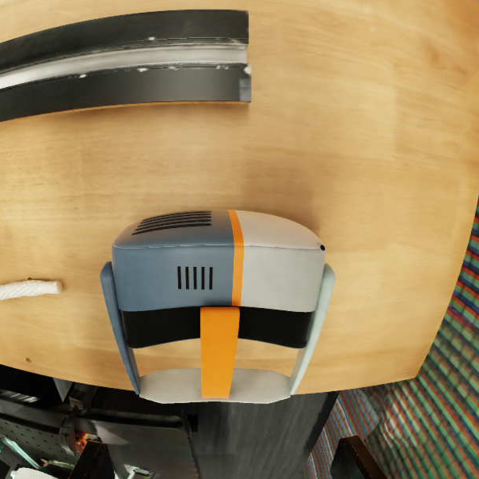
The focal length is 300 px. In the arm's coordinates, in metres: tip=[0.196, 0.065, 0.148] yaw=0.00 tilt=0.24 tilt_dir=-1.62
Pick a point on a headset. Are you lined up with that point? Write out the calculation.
Headset: at (210, 277)
Going straight down, the gripper lands at: (218, 317)
Error right in the picture ~ -0.005 m
Error up in the picture ~ 0.024 m
Picture right, in the arm's axes = (cos(yaw), sin(yaw)) = (cos(0.00), sin(0.00)) = (1.000, 0.000)
Picture up, in the arm's axes = (-sin(yaw), cos(yaw)) = (0.000, 1.000)
Move = error right * picture right + error up * picture up = -0.005 * (1.000, 0.000) + 0.024 * (0.000, 1.000) = (-0.005, 0.024) m
Goal = tip + move = (0.196, 0.065) + (-0.005, 0.024) = (0.191, 0.089) m
Distance to move = sqrt((-0.005)**2 + 0.024**2) = 0.025 m
Lined up (within 0.02 m)? 0.025 >= 0.02, so no
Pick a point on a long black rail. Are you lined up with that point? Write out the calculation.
Long black rail: at (38, 69)
Going straight down, the gripper lands at: (218, 317)
Error right in the picture ~ -0.138 m
Error up in the picture ~ 0.173 m
Picture right, in the arm's axes = (cos(yaw), sin(yaw)) = (cos(0.00), sin(0.00)) = (1.000, 0.000)
Picture up, in the arm's axes = (-sin(yaw), cos(yaw)) = (0.000, 1.000)
Move = error right * picture right + error up * picture up = -0.138 * (1.000, 0.000) + 0.173 * (0.000, 1.000) = (-0.138, 0.173) m
Goal = tip + move = (0.196, 0.065) + (-0.138, 0.173) = (0.058, 0.238) m
Distance to move = sqrt((-0.138)**2 + 0.173**2) = 0.221 m
Lined up (within 0.02 m)? 0.221 >= 0.02, so no
